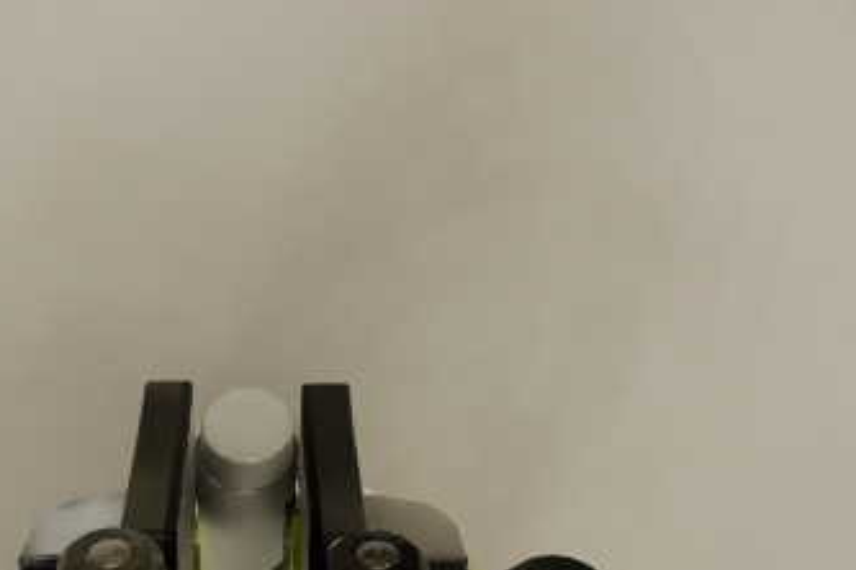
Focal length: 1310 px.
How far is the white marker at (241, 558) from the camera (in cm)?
19.9
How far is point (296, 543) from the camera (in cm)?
31.4
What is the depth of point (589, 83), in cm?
32.7
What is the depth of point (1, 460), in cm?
32.0
